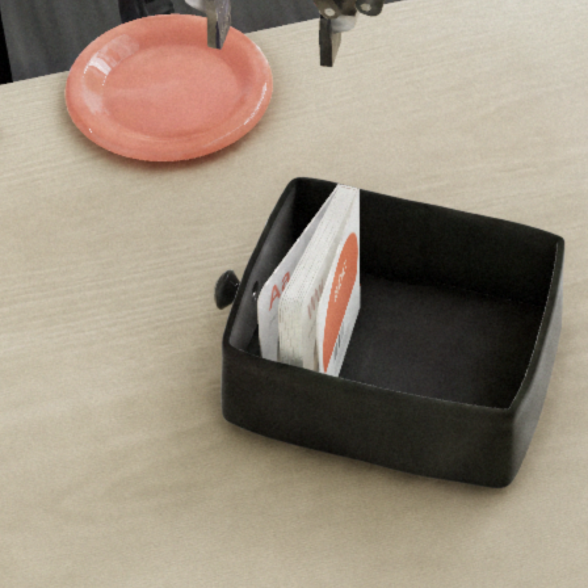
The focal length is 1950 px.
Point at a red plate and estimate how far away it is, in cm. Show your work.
Position in the image: (204, 95)
Endpoints: (65, 87), (273, 87)
Span in the image = 273 - 65 = 208 px
Real span ≈ 13.5 cm
Depth = focal length · real span / span in the image = 1950 · 13.5 / 208 = 126.6 cm
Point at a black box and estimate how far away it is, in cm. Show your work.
Position in the image: (479, 366)
Endpoints: (354, 459), (411, 200)
Span in the image = √((411 - 354)² + (459 - 200)²) = 265 px
Real span ≈ 15.4 cm
Depth = focal length · real span / span in the image = 1950 · 15.4 / 265 = 113.3 cm
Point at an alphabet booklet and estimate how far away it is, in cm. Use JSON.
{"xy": [327, 260], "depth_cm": 103.5}
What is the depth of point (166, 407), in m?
1.10
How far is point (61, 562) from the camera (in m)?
1.03
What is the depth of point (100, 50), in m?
1.29
